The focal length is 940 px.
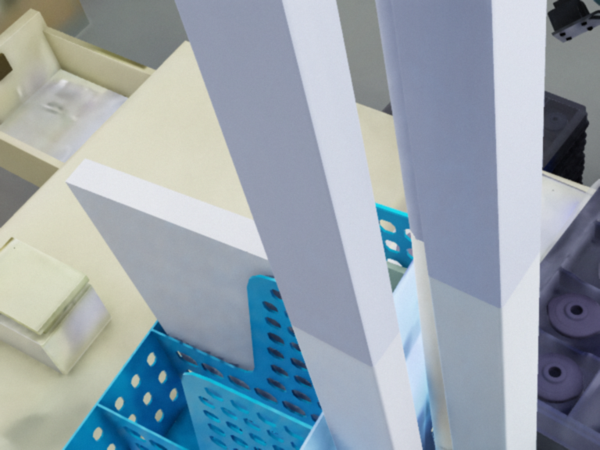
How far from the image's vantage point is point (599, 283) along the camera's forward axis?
0.726m

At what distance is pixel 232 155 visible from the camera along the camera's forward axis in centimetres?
36.0

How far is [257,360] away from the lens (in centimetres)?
73.9

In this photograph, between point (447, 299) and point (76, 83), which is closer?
point (447, 299)

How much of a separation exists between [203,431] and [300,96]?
1.378ft

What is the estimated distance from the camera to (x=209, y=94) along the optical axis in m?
0.335

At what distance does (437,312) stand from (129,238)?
29.4 cm

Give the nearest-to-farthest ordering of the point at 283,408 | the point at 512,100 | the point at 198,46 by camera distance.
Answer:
the point at 198,46
the point at 512,100
the point at 283,408

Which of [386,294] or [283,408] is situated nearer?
[386,294]

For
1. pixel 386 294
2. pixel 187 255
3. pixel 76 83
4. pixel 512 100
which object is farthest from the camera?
pixel 76 83

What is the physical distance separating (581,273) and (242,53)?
0.503 m

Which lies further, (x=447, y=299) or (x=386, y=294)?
(x=447, y=299)

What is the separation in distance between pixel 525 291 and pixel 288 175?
0.563 feet

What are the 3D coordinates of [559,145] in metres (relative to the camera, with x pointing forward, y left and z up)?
(1.517, -0.419, 0.128)

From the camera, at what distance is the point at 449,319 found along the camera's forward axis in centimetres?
48.0

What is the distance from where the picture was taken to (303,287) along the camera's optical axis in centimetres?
41.3

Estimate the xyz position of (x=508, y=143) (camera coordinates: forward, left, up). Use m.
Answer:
(0.362, -0.080, 0.031)

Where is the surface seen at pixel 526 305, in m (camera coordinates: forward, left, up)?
(0.474, -0.114, -0.040)

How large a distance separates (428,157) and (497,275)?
7.1 cm

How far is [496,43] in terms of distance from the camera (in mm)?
315

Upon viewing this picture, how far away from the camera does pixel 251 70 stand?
1.004ft

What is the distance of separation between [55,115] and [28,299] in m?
0.516

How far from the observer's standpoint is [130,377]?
817 mm
